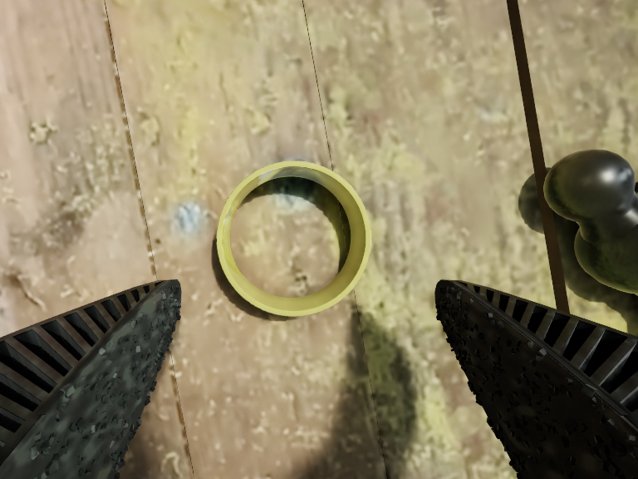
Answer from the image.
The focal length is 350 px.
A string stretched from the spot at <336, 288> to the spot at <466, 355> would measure 5.2 centimetres.
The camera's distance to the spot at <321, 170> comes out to 11.6 centimetres.
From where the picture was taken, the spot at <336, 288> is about 12.6 centimetres away.
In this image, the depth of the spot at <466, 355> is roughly 8.3 centimetres.
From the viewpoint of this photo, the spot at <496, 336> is 7.3 centimetres away.
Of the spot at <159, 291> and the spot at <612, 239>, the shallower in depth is the spot at <159, 291>.
